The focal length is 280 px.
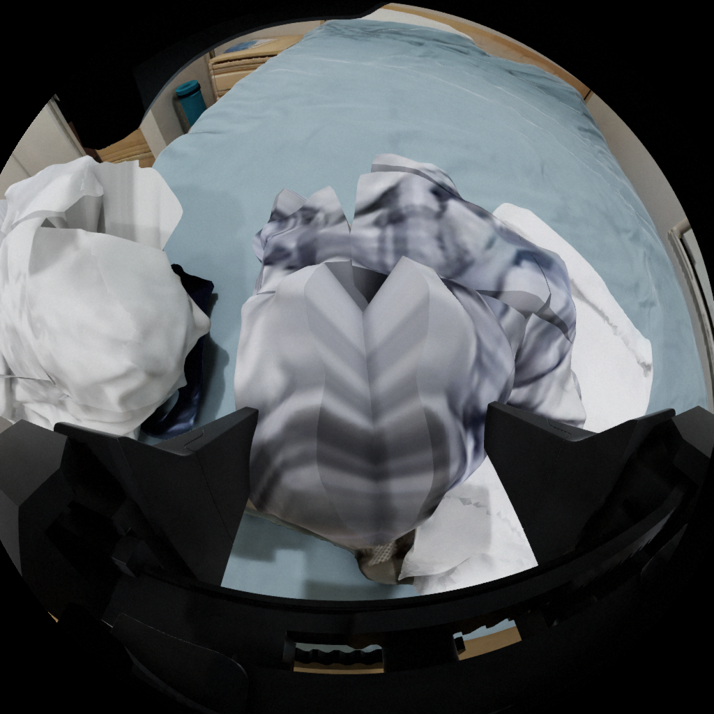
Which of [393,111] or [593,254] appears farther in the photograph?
[393,111]

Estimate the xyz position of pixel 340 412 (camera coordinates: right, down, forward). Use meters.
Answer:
(-0.005, 0.018, 0.088)

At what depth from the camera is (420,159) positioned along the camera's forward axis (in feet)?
1.06

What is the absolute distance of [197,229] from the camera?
0.865 ft

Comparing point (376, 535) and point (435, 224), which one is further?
point (435, 224)

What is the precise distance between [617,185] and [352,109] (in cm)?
80.1

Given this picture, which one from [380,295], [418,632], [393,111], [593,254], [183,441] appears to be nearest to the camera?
[418,632]

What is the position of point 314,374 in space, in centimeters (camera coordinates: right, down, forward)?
(-1.4, 0.5, 8.7)

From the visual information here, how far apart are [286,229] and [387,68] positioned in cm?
72.7

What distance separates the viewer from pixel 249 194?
28.4 centimetres

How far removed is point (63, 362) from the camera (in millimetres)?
85

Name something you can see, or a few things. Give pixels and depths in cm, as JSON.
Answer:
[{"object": "plaid shirt", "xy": [363, 309], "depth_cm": 13.6}]

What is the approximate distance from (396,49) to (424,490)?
1155mm

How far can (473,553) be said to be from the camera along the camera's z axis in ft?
0.49

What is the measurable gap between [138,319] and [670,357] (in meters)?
0.76

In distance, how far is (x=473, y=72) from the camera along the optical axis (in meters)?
0.53

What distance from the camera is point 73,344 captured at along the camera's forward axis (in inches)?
3.31

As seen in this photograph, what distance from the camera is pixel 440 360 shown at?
0.08m
